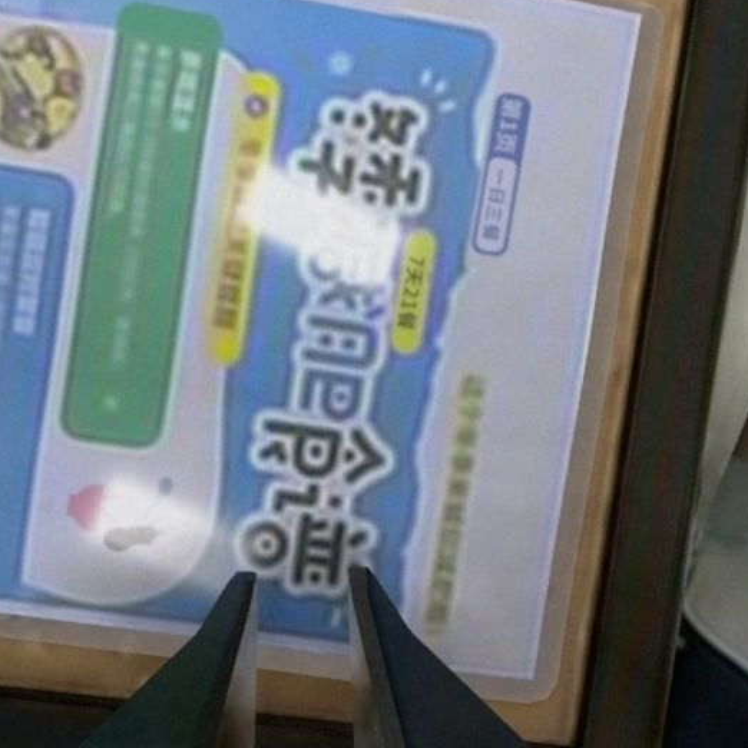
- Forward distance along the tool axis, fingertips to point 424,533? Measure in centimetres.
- 5 centimetres
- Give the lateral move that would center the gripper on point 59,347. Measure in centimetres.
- left: 7 centimetres
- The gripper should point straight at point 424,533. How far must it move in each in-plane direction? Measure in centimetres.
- right: 4 centimetres, up: 0 centimetres
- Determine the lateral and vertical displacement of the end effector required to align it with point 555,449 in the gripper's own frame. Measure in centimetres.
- right: 8 centimetres, up: 3 centimetres
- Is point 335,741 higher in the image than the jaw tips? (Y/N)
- N
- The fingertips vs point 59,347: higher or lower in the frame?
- lower
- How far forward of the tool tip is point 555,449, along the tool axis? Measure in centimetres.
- 5 centimetres
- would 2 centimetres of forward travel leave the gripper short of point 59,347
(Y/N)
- Y
